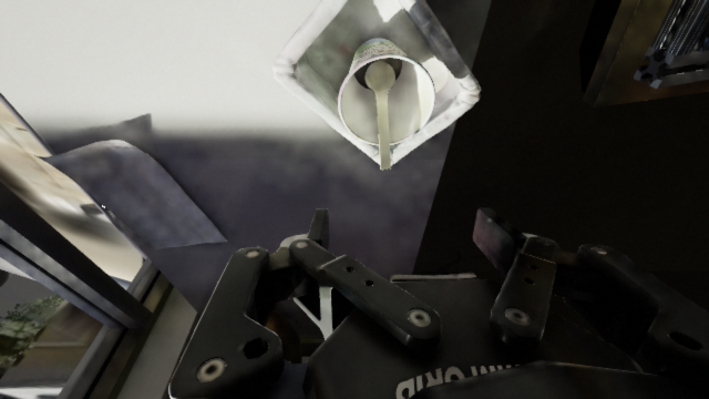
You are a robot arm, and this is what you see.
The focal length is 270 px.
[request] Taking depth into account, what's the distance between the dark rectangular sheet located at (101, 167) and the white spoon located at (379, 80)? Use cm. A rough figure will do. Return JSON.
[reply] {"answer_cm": 49}
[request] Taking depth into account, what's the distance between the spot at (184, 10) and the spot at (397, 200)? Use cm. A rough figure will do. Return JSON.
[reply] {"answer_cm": 41}
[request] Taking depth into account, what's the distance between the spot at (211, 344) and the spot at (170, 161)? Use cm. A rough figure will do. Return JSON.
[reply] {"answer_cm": 49}
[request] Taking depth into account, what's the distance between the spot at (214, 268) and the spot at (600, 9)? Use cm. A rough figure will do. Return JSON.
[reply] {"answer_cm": 87}
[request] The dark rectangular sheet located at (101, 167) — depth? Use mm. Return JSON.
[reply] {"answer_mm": 458}
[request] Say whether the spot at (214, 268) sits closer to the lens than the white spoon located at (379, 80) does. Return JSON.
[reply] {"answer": false}
